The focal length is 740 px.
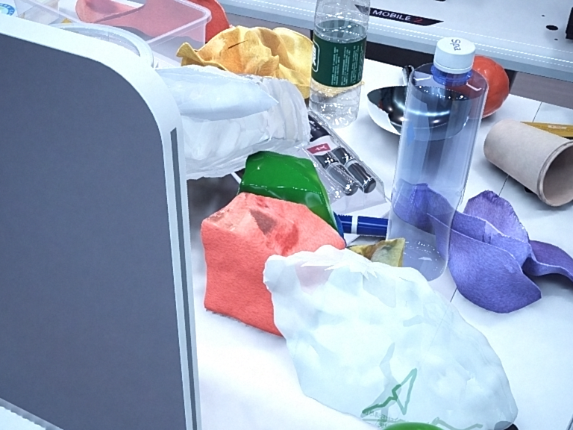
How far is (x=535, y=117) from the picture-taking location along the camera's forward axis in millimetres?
947

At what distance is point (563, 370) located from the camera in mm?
623

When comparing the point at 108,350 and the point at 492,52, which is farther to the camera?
the point at 492,52

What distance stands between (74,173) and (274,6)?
37.44 inches

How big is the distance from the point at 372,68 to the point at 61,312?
699mm

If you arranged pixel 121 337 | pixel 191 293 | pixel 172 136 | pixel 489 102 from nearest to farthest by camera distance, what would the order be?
1. pixel 172 136
2. pixel 191 293
3. pixel 121 337
4. pixel 489 102

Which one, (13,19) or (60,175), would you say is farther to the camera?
(60,175)

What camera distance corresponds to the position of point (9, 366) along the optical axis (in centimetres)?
51.7

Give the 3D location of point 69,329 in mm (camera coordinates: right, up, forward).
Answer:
(-133, -70, 451)

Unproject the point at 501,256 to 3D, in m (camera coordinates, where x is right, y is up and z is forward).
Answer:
(0.185, -0.036, 0.638)

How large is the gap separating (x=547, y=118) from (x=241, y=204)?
515 millimetres

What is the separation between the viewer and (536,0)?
127.3 cm

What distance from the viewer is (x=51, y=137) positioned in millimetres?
356

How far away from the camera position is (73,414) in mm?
514

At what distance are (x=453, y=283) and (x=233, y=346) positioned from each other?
0.723ft

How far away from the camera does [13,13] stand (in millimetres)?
1068

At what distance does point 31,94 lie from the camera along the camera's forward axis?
0.345m
